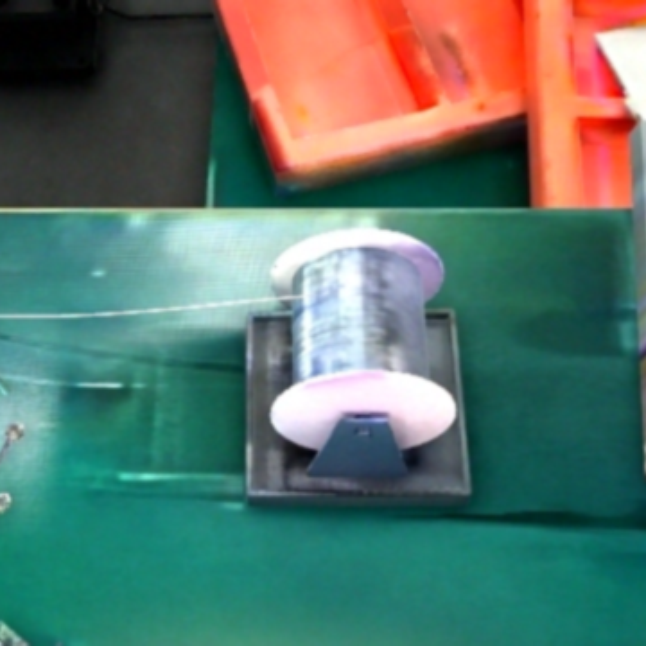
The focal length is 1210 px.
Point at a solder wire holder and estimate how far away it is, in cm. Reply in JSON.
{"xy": [374, 386], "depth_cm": 44.4}
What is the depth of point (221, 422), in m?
0.53
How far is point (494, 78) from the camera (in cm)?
103.1
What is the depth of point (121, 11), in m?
1.16
